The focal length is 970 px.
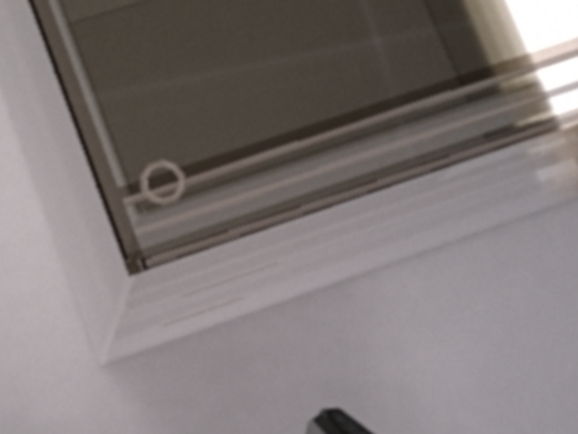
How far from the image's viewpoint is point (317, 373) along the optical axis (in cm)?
24.0

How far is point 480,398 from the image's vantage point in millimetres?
248

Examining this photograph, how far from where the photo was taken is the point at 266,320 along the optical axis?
0.791ft

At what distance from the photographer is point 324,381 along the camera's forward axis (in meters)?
0.240

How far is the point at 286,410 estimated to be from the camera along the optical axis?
23.6 centimetres

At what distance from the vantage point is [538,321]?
0.257 meters

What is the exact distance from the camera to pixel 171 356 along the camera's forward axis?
0.766ft

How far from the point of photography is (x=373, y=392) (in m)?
0.242
